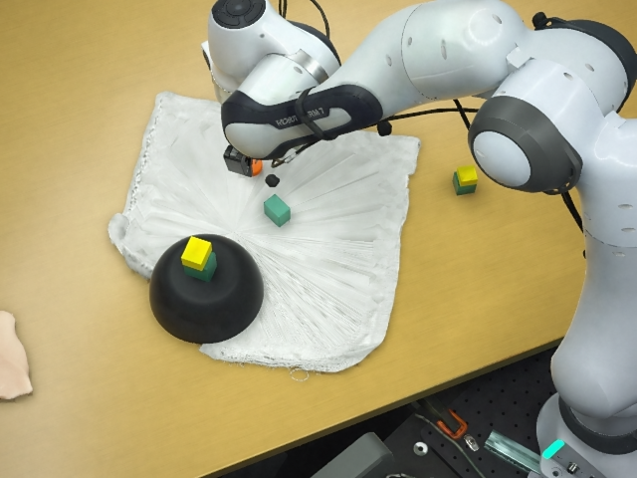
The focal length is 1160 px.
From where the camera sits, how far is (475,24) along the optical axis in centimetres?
118.8

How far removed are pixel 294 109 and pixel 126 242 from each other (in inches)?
18.79

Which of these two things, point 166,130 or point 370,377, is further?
point 166,130

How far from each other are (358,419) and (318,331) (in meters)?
0.140

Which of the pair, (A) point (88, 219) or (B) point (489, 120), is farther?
(A) point (88, 219)

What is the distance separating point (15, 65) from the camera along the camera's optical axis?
1887mm

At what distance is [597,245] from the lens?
123.5cm

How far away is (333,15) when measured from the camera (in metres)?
1.941

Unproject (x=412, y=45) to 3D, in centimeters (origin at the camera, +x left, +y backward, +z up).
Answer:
(-10.1, -123.9, 20.7)

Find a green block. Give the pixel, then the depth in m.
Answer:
(210, 266), 1.597 m

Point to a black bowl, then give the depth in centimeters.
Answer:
[170, 290], 162.2 centimeters

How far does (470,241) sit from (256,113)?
485 mm

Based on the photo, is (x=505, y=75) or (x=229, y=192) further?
(x=229, y=192)

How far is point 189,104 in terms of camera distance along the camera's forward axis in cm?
184.9

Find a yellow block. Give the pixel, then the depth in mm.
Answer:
(195, 249), 1577 mm

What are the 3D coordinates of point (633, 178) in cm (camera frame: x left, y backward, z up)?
(-31.5, -115.9, 6.0)

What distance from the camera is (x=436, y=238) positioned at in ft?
5.723

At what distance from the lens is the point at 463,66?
1202mm

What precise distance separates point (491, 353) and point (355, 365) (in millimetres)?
195

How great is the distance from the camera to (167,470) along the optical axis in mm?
1572
